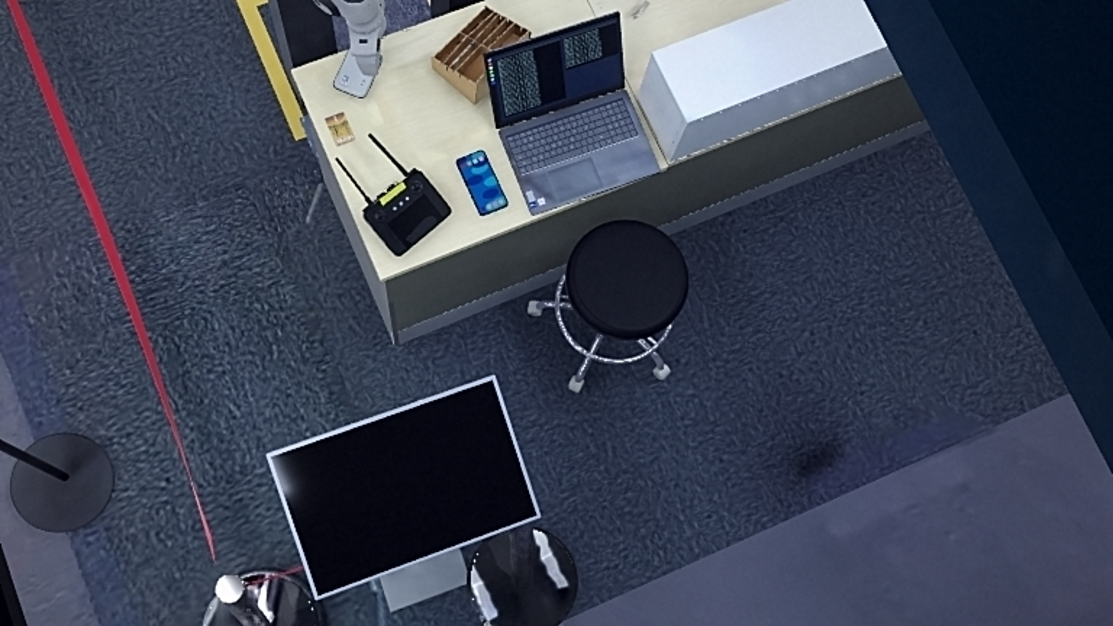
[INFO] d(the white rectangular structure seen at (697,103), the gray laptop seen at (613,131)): 1.0 feet
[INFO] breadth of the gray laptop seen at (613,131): 1.2 feet
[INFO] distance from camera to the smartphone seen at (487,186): 10.8 feet
